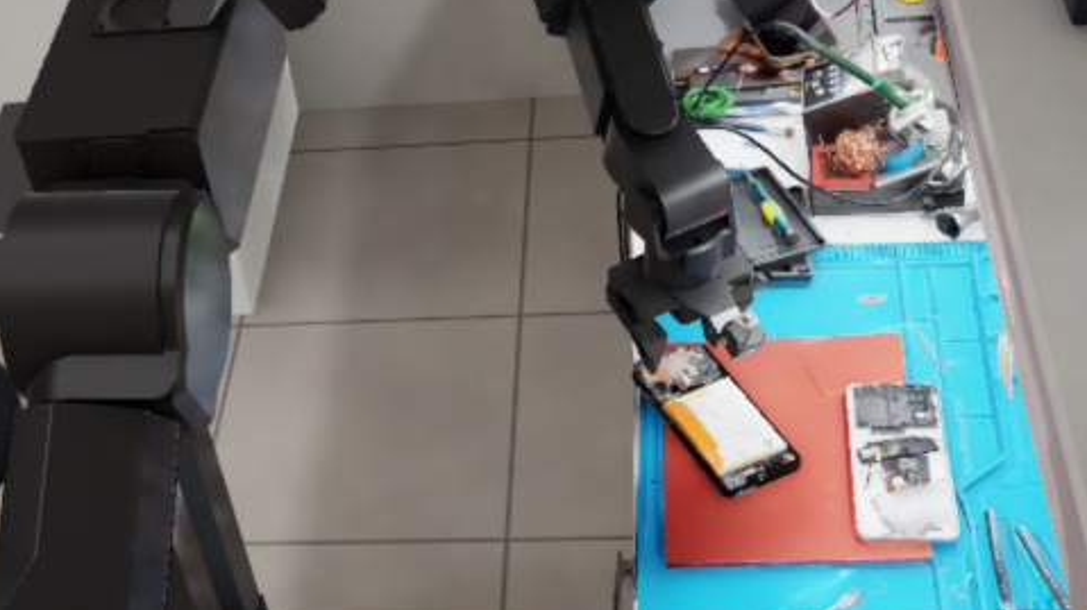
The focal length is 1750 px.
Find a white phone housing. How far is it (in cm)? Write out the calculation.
Location: (890, 522)
Edge pixels: (853, 466), (948, 458)
Span in the image = √((948 - 853)² + (466 - 458)²) = 95 px
Physical span ≈ 7.4 cm
Depth = focal length × physical span / span in the image = 1750 × 7.4 / 95 = 136.3 cm
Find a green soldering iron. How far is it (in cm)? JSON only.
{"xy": [879, 85], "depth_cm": 157.2}
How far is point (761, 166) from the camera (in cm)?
168.4
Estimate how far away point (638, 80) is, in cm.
137.3
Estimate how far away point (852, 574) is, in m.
1.337
